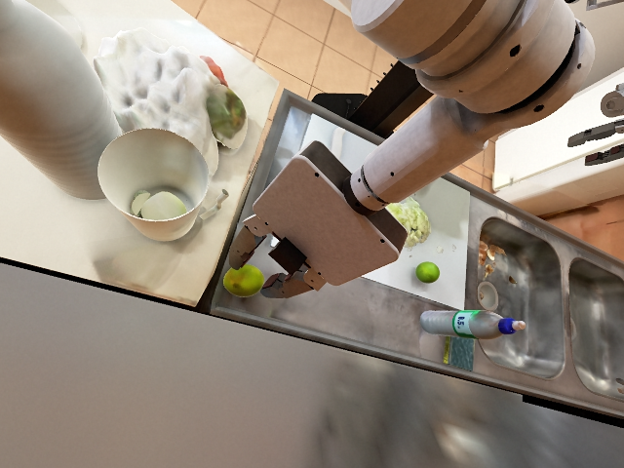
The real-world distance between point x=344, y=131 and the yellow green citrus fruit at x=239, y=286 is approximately 458 mm.
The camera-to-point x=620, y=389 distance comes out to 591 mm.
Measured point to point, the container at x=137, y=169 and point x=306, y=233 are 302 mm apart.
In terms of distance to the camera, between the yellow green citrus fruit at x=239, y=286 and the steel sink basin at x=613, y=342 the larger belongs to the steel sink basin.
